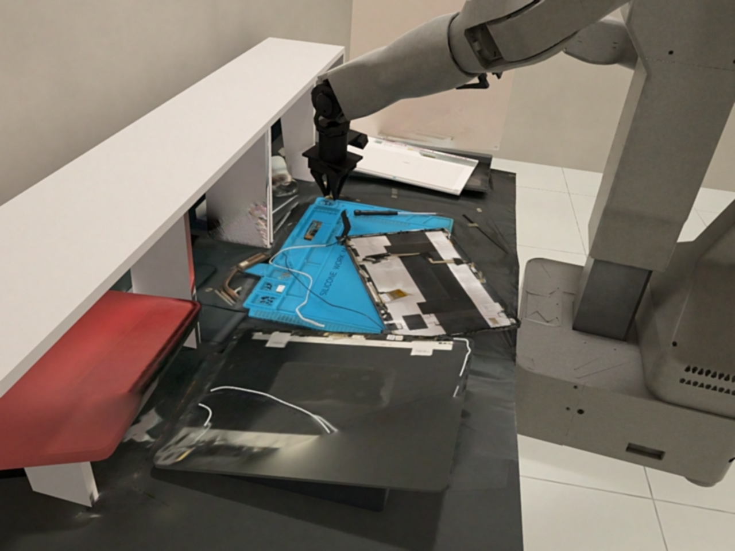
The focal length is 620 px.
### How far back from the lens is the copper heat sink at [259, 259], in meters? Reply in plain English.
The distance between the camera and the copper heat sink at [259, 259] comes out to 1.115 meters.

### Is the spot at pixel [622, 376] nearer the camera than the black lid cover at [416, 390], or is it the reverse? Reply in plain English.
Of the spot at pixel [622, 376] and the black lid cover at [416, 390], the shallower in depth is the black lid cover at [416, 390].

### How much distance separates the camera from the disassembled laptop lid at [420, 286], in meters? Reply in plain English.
The scene depth at the disassembled laptop lid at [420, 286] is 1.090 meters.

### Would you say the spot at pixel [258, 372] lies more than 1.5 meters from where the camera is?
No.

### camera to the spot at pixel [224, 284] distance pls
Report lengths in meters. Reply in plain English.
The distance from the camera to the spot at pixel [224, 284] is 1.046 meters.

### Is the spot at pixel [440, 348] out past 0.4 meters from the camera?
Yes.

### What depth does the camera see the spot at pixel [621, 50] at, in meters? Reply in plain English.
From where the picture was taken, the spot at pixel [621, 50] is about 1.292 meters away.

